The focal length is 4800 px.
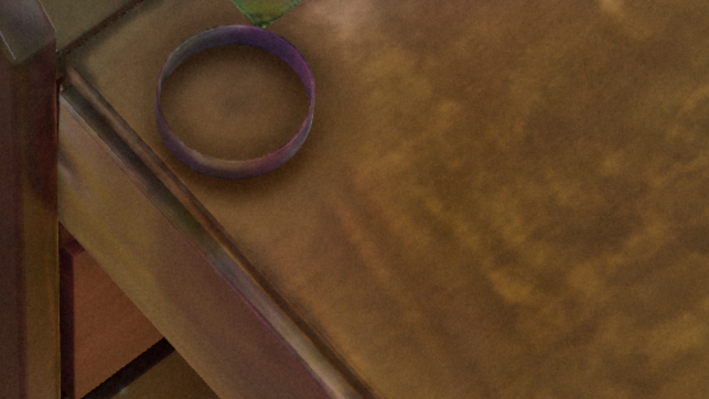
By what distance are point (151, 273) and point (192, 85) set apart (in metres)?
0.093

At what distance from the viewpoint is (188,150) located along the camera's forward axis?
1.653m

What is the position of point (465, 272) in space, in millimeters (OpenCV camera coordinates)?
(38, 25, 1654)

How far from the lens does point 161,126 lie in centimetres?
166.1

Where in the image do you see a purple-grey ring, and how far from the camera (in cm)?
(233, 169), 165.5 cm

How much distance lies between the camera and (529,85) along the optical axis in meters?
1.689

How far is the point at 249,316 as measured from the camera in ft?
5.524

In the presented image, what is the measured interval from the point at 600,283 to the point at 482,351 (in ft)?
0.161

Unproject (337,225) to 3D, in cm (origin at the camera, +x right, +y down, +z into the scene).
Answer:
(-0.6, 0.9, 165.8)

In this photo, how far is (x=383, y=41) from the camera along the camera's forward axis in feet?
5.552

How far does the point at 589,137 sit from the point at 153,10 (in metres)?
0.159

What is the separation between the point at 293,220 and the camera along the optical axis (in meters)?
1.658

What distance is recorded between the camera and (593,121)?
1.684 meters

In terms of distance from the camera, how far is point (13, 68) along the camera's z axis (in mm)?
1664

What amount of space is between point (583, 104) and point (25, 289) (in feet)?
0.813
